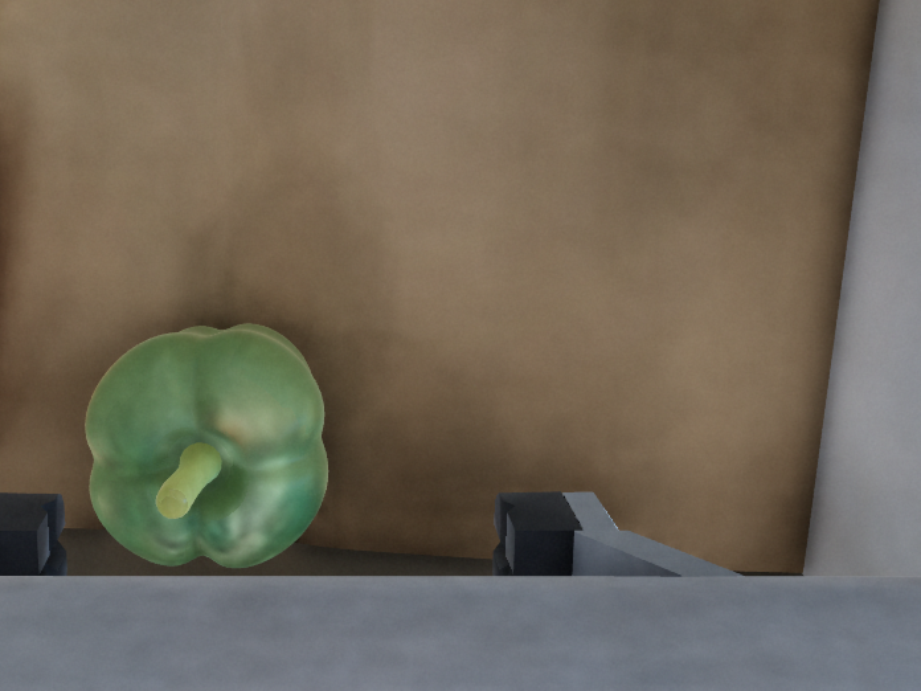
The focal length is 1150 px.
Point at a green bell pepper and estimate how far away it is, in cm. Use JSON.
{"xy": [222, 494], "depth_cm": 22.0}
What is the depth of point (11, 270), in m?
0.27
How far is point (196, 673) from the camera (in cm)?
10.6
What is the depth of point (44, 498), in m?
0.17
